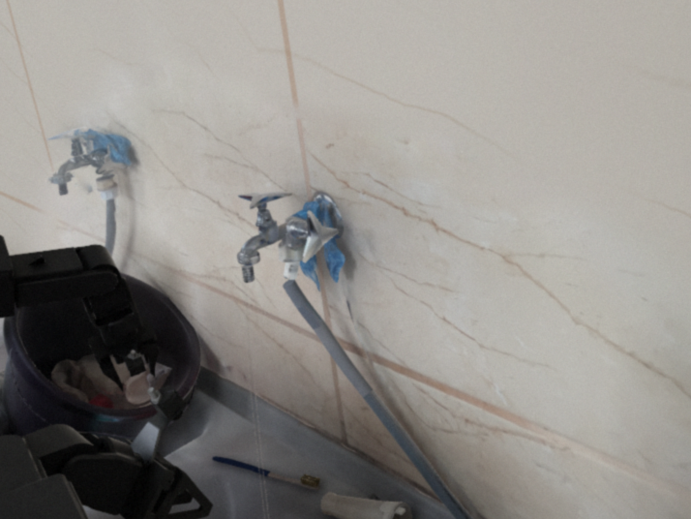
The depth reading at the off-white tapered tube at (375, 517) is 1.1 m.
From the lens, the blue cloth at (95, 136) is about 1.5 m away.
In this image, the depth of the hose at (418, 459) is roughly 1.1 m.
